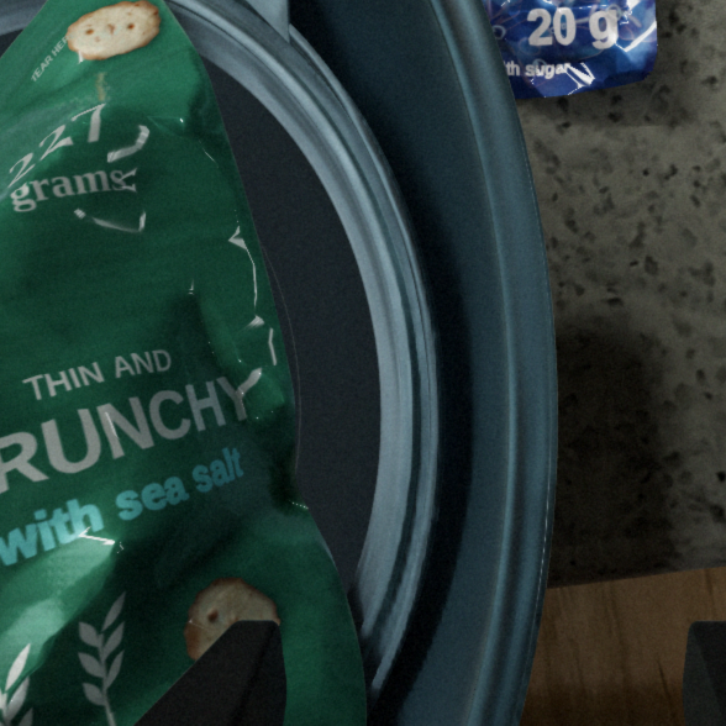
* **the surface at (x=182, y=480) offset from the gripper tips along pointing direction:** 0.073 metres
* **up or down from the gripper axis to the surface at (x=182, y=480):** Down
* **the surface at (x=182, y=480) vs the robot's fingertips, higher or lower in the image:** Higher
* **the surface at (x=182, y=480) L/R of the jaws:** Left
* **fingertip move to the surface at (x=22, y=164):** Left by 0.089 metres, up by 0.017 metres and forward by 0.111 metres
